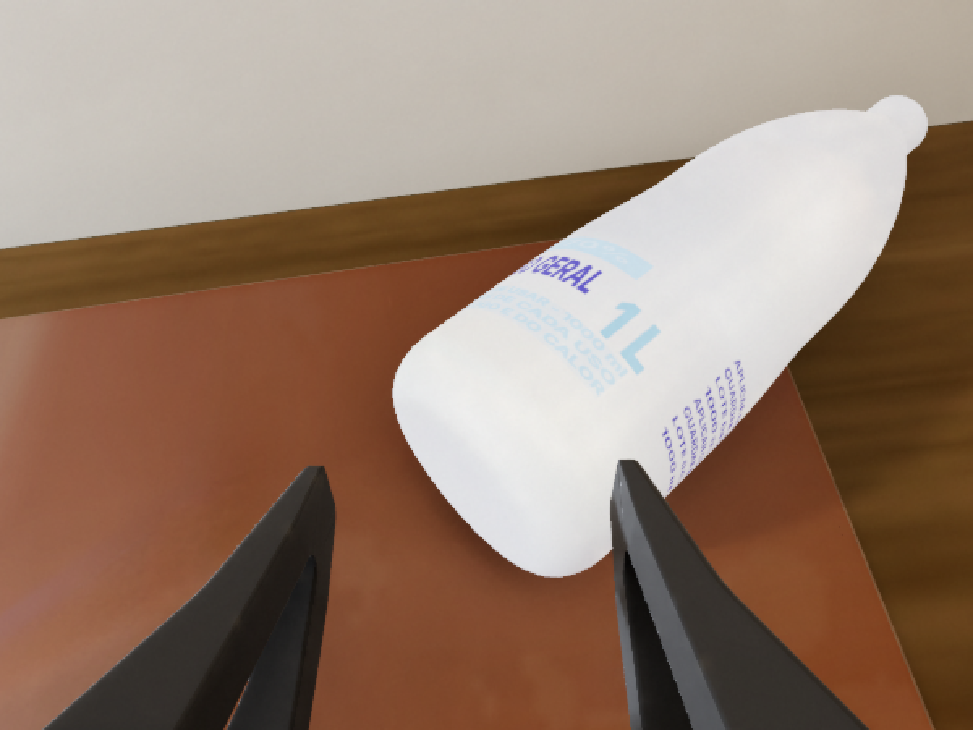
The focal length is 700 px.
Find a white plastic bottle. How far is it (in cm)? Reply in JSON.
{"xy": [569, 331], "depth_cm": 18.3}
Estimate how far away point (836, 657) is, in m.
0.213
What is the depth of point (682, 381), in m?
0.188
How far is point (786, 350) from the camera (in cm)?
21.7
